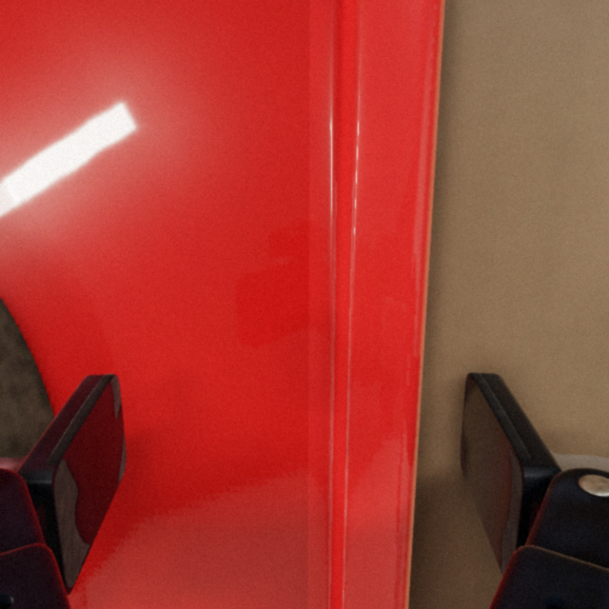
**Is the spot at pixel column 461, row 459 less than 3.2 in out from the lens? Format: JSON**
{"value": false}

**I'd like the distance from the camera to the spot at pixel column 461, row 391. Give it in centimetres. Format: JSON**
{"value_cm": 14.9}

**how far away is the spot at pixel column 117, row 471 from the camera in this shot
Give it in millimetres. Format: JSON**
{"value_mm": 131}

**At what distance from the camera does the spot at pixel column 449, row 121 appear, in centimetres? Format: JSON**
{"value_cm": 13.3}

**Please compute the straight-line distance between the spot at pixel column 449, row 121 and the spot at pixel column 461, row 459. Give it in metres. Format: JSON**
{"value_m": 0.068}

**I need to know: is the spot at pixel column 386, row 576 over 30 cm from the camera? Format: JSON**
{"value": false}

